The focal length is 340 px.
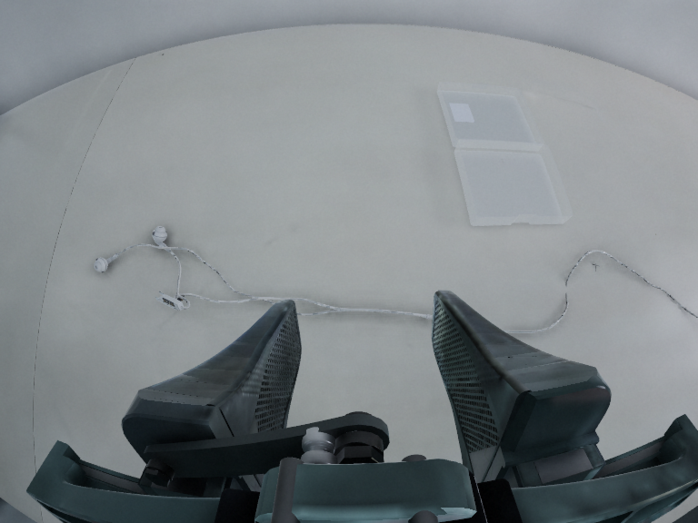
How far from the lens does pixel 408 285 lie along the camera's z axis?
28.1 cm

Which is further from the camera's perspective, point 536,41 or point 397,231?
point 536,41

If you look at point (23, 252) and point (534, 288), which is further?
point (23, 252)

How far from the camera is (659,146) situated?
342 mm

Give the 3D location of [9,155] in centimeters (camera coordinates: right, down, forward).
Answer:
(-62.1, -19.4, 37.1)

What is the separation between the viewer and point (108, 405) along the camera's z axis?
24.5cm

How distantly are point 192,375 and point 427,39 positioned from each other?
1.633 feet

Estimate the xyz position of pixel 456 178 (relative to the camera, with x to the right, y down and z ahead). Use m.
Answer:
(0.107, -0.082, 0.316)

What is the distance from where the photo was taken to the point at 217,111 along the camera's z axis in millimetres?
357

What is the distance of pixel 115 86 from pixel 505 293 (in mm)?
605

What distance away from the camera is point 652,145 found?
341mm

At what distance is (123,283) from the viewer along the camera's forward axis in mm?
286

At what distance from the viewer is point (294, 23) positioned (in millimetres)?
411

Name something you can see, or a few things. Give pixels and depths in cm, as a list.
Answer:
- translucent case (523, 175): 31.5 cm

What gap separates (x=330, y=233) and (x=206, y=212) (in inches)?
4.96

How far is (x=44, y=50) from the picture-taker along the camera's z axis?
338 mm

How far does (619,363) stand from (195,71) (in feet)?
2.04

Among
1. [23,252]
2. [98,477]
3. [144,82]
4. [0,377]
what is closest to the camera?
[98,477]
